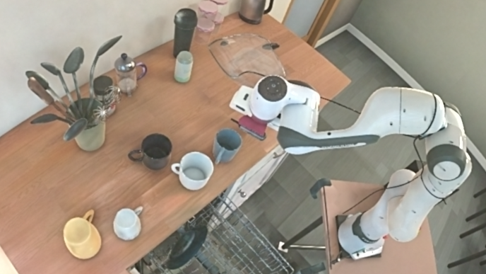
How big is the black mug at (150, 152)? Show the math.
Actual size ≈ 11.5 cm
Opposite edges: (144, 166), (160, 133)
Apparent size = √((160 − 144)² + (166 − 133)²) = 37 px
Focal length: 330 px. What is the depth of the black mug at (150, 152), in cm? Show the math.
Depth = focal length × actual size ÷ apparent size = 330 × 11.5 ÷ 37 = 102.6 cm
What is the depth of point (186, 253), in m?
1.11
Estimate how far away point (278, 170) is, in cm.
224.0
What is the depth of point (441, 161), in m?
0.60
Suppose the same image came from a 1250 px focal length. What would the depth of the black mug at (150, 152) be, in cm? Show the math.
Depth = focal length × actual size ÷ apparent size = 1250 × 11.5 ÷ 37 = 388.5 cm
